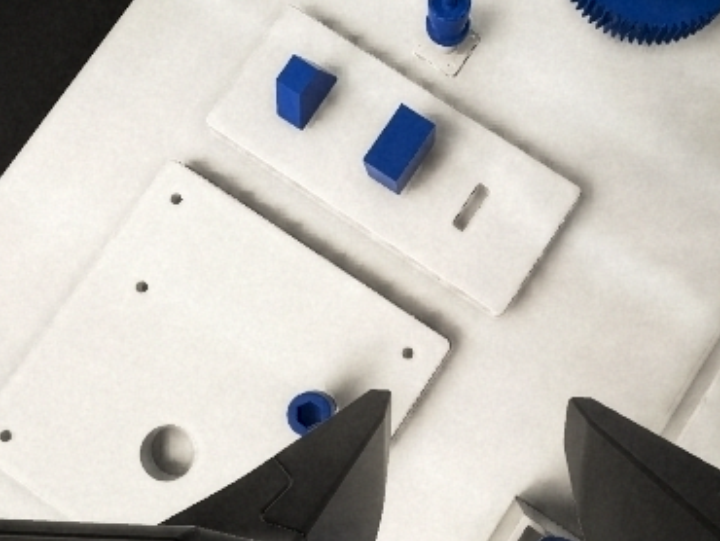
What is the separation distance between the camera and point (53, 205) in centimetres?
21.0

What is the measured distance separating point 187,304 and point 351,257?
54 mm

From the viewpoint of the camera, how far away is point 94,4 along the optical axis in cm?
22.5

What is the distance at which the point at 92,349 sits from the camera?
193 millimetres

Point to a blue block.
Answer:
(304,100)

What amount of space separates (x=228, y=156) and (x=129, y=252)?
0.045 m

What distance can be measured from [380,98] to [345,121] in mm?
14

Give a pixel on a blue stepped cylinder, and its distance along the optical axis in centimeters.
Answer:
[448, 28], 17.7 centimeters

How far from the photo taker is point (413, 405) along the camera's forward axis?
0.609 ft

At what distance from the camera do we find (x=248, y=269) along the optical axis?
0.190 meters

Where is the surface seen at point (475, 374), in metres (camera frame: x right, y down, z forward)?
(0.039, 0.034, 0.185)

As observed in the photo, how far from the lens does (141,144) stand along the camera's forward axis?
0.685 feet

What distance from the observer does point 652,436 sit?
3.19 inches

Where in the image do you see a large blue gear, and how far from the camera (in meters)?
(639,2), 0.184 meters

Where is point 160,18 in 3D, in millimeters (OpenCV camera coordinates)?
(-68, -88, 214)

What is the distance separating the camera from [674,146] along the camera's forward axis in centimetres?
18.6

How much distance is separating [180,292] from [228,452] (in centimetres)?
5.3
